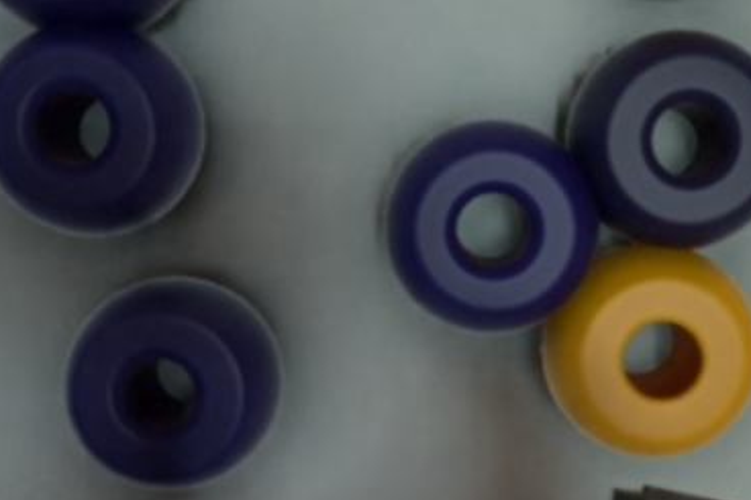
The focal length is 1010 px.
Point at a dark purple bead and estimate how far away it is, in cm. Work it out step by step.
Position in the image: (629, 194)
Edge pixels: (635, 39), (728, 236)
Span in pixels = sqrt((728 - 635)^2 + (236 - 39)^2) = 218 px
Actual span: about 3.0 cm
Distance from the camera = focal length * actual span / span in pixels = 1010 * 3.0 / 218 = 13.9 cm
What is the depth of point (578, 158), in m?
0.14
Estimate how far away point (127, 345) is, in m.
0.14
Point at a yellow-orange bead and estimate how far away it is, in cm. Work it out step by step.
Position in the image: (725, 333)
Edge pixels: (589, 436), (721, 267)
Span in pixels = sqrt((721 - 589)^2 + (436 - 267)^2) = 214 px
Actual span: about 3.0 cm
Distance from the camera = focal length * actual span / span in pixels = 1010 * 3.0 / 214 = 14.2 cm
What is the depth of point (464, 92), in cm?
15.2
